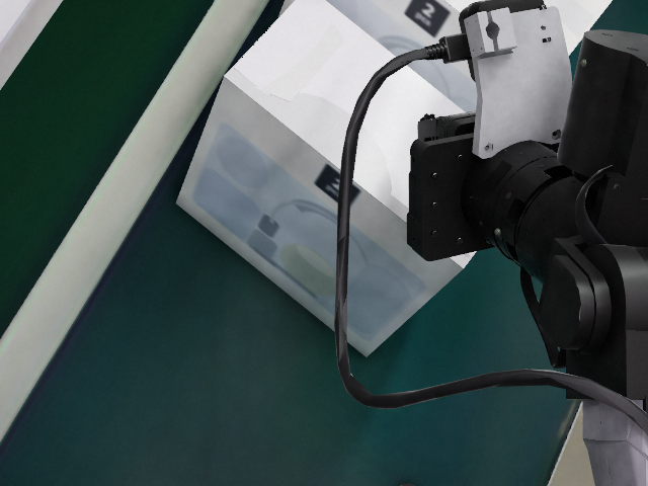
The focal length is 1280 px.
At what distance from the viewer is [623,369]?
1.647ft

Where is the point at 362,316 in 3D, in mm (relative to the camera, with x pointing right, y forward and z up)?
(28, 921, -53)

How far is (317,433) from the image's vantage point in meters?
0.94

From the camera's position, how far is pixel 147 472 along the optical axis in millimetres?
907

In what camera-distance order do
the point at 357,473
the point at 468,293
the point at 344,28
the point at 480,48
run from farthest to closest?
the point at 468,293 → the point at 357,473 → the point at 344,28 → the point at 480,48

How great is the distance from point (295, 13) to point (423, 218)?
209 millimetres

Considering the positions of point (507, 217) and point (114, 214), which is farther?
point (114, 214)

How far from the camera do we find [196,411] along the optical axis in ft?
3.05

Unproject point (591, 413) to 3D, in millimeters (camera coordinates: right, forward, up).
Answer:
(111, 533, -71)

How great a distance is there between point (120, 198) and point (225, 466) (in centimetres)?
21.5

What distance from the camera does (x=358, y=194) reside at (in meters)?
0.79

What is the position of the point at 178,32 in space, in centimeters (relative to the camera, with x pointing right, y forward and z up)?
(-11.7, 103.1, 16.9)

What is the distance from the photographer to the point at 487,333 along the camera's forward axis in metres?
1.00

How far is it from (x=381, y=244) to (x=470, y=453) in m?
0.23

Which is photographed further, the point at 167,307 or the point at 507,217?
the point at 167,307

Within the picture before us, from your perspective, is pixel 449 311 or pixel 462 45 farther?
pixel 449 311

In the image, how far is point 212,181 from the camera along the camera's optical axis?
2.977 feet

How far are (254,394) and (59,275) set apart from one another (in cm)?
16.7

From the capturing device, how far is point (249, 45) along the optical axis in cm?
103.8

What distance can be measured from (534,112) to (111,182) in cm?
41.7

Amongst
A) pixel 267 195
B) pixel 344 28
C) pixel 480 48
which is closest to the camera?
pixel 480 48

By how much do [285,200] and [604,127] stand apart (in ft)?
1.10

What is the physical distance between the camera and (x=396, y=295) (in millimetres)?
861
